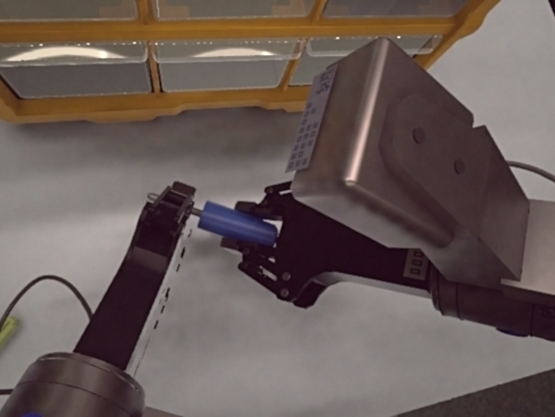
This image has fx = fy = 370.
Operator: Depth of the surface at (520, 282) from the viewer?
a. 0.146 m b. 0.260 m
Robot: a.
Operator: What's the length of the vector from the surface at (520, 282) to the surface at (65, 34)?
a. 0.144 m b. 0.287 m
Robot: b.
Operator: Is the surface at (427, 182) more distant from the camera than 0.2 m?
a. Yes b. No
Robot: b.
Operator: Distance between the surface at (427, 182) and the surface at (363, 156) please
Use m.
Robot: 0.019 m
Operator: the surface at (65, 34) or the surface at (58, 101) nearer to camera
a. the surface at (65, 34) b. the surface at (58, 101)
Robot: a.
